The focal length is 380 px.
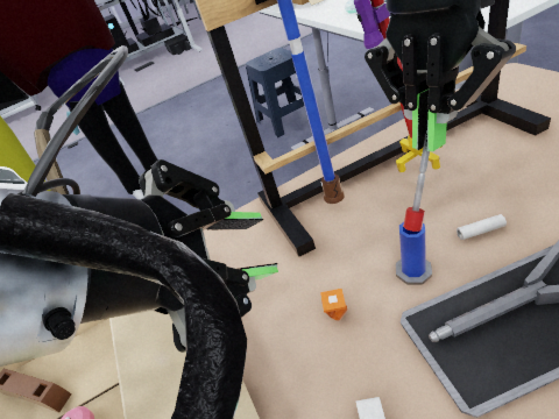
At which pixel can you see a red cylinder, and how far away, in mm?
[415, 225], 406 mm

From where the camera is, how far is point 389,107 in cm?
59.2

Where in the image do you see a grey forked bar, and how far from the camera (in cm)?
[486, 313], 42.9 cm

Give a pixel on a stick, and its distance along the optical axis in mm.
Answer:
(306, 83), 500 mm

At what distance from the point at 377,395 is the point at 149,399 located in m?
0.24

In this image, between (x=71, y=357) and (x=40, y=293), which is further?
(x=71, y=357)

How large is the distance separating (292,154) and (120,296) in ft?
1.28

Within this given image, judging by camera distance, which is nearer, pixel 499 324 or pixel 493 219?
pixel 499 324

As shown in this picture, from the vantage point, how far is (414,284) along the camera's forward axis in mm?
505

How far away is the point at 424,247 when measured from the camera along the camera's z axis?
476mm

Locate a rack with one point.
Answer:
[302, 243]

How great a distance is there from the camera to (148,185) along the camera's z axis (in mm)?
281

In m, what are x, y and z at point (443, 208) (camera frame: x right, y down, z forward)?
(0.254, -0.001, 0.592)

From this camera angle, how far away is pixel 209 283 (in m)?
0.16

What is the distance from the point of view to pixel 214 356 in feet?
0.46

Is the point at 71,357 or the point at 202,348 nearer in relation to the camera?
the point at 202,348

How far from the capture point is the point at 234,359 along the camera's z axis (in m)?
0.14

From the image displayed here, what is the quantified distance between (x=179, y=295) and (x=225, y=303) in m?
0.02

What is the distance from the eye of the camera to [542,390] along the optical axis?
0.38m

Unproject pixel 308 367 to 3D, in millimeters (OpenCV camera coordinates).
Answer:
(34, 190, 458)

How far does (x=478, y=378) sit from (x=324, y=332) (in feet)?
0.57
